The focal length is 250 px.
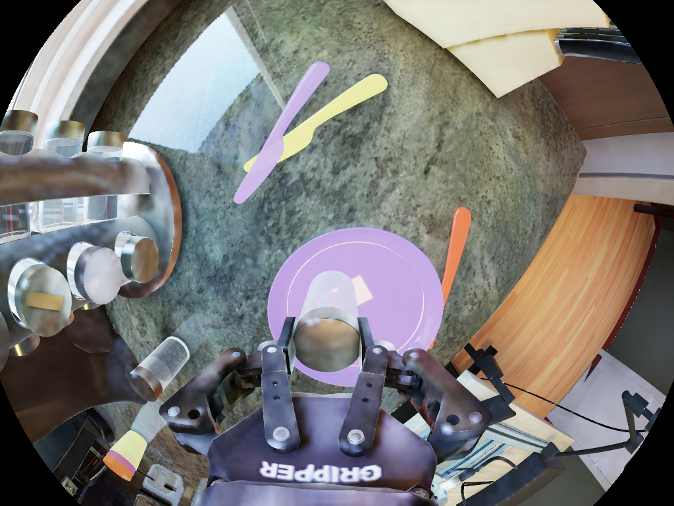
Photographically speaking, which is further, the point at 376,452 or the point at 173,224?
the point at 173,224

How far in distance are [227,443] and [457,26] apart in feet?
1.144

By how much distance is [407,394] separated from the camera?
11.4cm

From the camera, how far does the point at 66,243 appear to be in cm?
10.7

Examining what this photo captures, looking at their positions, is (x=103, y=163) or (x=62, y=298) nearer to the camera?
(x=62, y=298)

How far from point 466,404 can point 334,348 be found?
0.086 meters

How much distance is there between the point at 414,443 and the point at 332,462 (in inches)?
1.18

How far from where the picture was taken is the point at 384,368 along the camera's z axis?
108 millimetres

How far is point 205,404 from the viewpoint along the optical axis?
3.13 inches

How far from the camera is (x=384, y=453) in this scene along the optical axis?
2.52 inches

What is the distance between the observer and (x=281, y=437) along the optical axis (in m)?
0.066

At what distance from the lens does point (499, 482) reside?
44.9 cm

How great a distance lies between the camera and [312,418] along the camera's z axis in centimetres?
8.1

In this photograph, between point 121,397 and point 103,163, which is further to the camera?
point 121,397

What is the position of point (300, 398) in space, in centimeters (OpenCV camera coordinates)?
(-1.5, 6.1, 9.1)

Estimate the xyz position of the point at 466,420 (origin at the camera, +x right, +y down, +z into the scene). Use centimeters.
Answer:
(5.0, 6.4, 7.1)

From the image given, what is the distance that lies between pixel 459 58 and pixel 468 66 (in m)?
0.015
